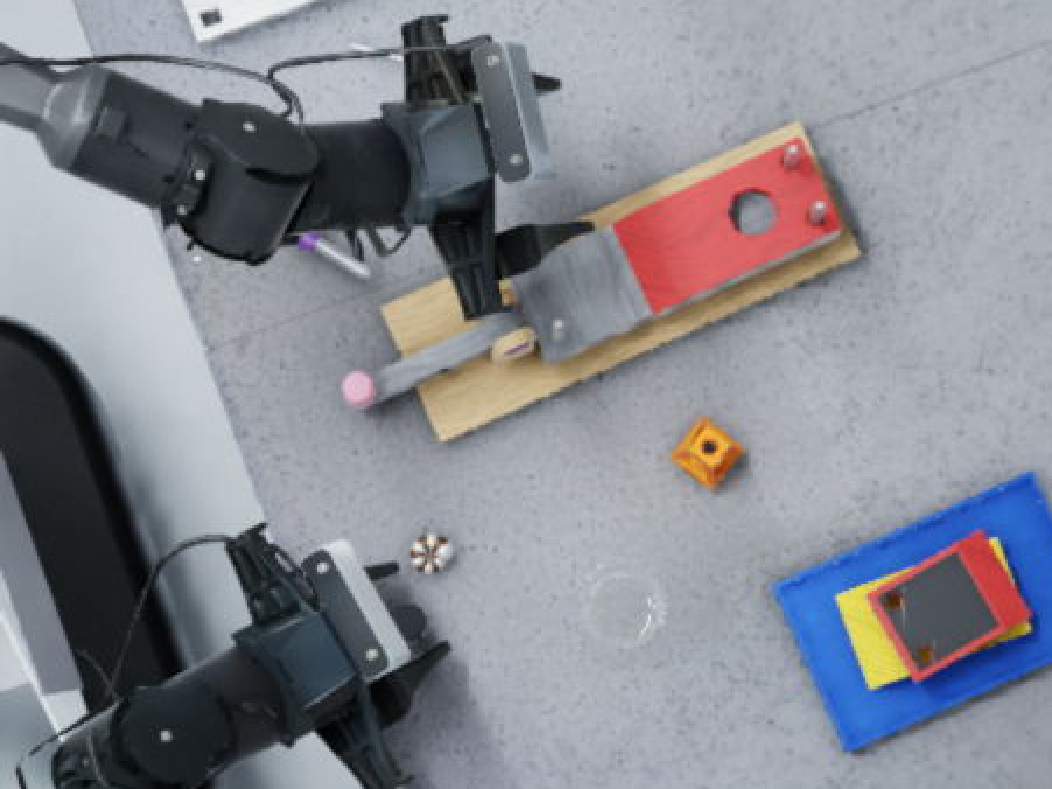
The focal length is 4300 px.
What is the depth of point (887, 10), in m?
2.453
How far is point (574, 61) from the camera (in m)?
2.447
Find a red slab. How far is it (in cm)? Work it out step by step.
Pixel: (950, 610)
Edges: (889, 639), (1006, 571)
Size in pixels = sqrt((1006 - 889)^2 + (639 - 571)^2) = 135 px
Real size: about 7.7 cm
Depth = focal length * real size / size in pixels = 4300 * 7.7 / 135 = 245.3 cm
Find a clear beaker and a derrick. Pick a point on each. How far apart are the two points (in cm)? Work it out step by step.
Clear beaker: at (623, 619), depth: about 238.4 cm
Derrick: at (710, 468), depth: about 238.6 cm
Offset across the image: about 9.7 cm
Depth offset = 238.6 - 238.4 = 0.2 cm
Straight-line distance = sqrt(offset across the image^2 + depth offset^2) = sqrt(9.7^2 + 0.2^2) = 9.7 cm
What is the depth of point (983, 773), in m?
2.403
